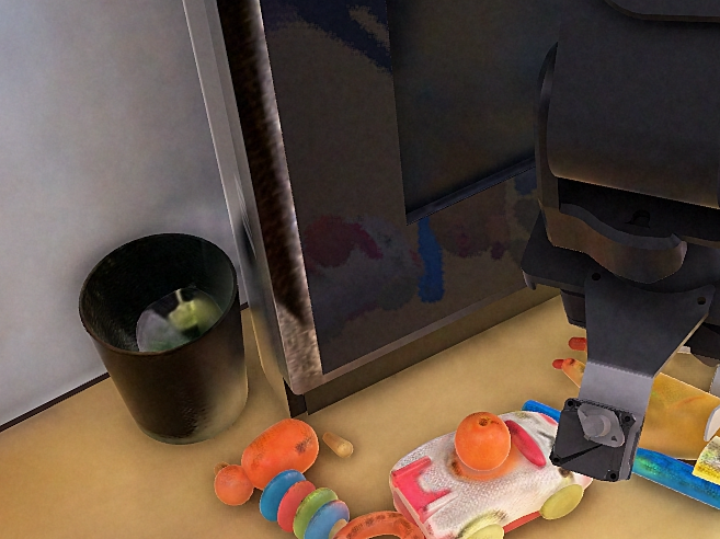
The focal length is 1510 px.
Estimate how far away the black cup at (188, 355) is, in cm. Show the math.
Real size ≈ 11.1 cm
Edges: (131, 241), (225, 429)
Apparent size = √((225 - 131)² + (429 - 241)²) = 210 px
Depth = focal length × real size / apparent size = 1510 × 11.1 / 210 = 79.8 cm
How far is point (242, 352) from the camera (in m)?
0.786
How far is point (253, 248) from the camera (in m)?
0.710
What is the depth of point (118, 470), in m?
0.797
